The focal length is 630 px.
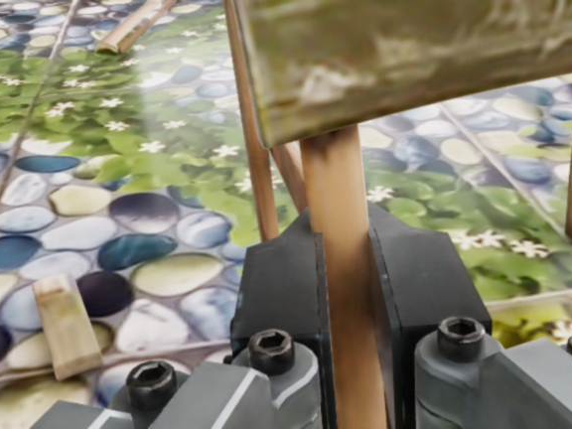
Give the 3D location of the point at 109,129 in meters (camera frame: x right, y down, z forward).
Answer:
(-0.168, -0.081, 0.600)

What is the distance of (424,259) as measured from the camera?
9.3cm

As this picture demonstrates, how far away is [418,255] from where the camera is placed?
0.308ft

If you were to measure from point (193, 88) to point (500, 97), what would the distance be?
327 millimetres

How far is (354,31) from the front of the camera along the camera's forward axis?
0.284 feet

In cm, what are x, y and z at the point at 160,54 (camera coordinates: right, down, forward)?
(-15.5, -19.8, 77.8)

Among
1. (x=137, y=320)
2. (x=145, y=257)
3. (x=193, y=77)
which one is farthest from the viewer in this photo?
(x=193, y=77)

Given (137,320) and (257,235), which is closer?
(137,320)

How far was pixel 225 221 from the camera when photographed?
1.525 feet

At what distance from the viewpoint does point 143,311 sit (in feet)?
1.262

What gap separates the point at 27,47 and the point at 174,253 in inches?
20.12

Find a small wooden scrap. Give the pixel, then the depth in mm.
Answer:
[74,335], 350 mm

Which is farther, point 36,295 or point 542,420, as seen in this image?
point 36,295

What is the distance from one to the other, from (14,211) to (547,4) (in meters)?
0.463

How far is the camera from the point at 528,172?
51.9cm

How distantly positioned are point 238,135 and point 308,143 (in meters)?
0.491

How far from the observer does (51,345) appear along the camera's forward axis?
345 mm

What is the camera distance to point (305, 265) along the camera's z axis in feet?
0.309
